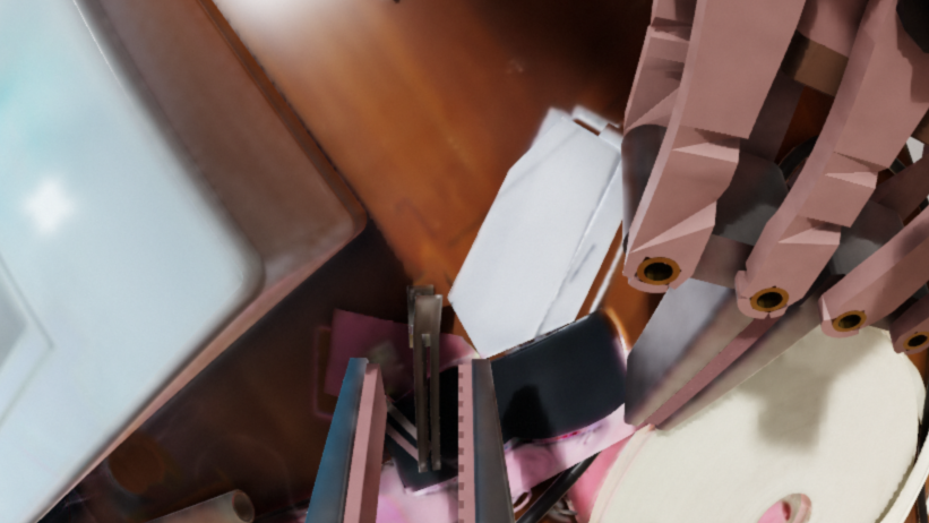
the white paper slips at (x=530, y=217) lateral offset from jaws - 31 millimeters to the right
TCP to the metal clip at (x=421, y=324) along tool axis - 32 millimeters
required lateral move for the spot at (x=560, y=253) - Right
